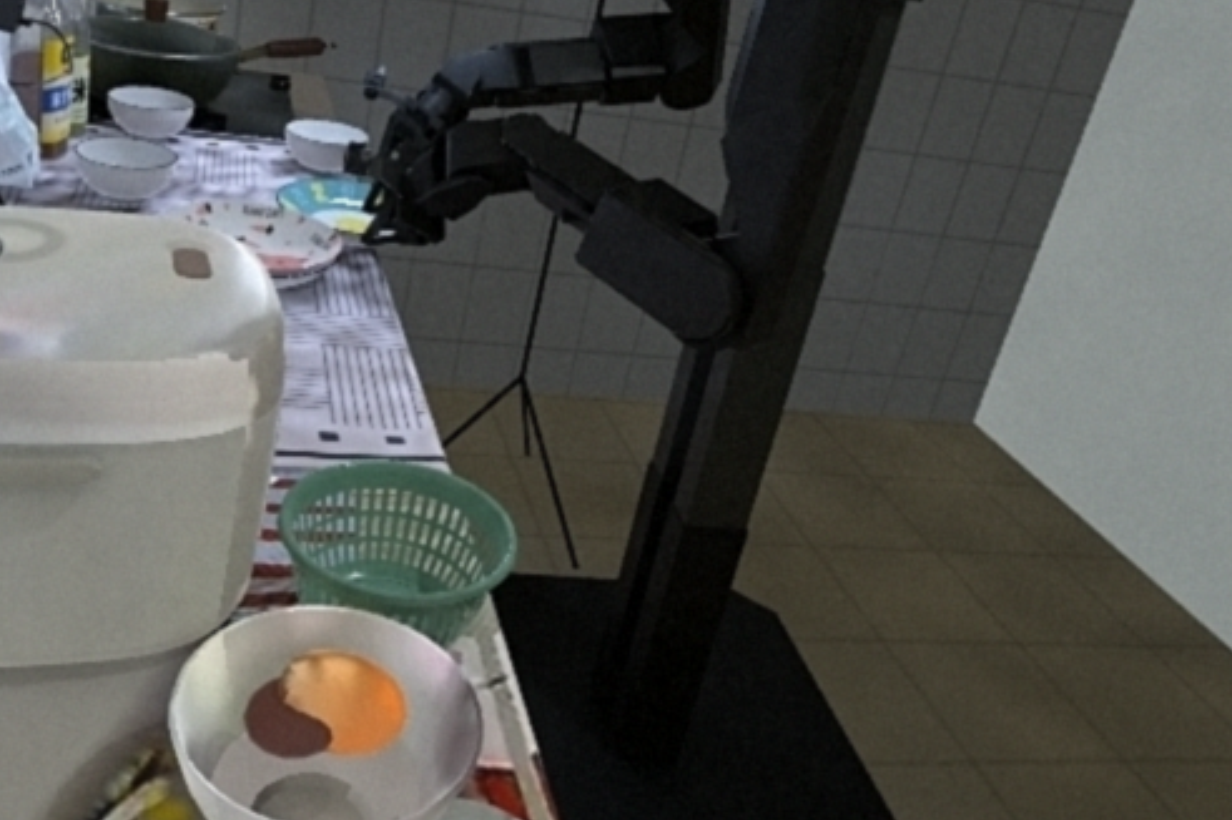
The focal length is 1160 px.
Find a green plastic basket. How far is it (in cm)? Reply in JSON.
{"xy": [355, 590], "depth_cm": 66.1}
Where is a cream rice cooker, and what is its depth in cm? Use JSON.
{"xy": [104, 517], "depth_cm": 61.7}
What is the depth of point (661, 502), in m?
1.425
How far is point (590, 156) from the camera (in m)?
1.122
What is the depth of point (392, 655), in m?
0.626
